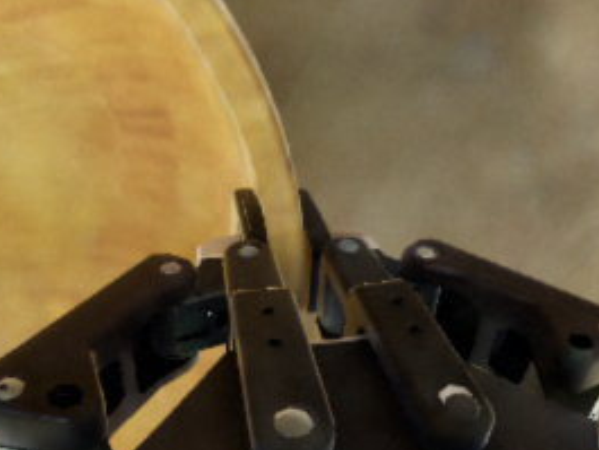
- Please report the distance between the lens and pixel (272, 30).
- Maybe 26.4 centimeters.
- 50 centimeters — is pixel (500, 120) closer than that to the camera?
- Yes.
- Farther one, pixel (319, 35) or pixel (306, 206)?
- Pixel (319, 35) is the farther one.
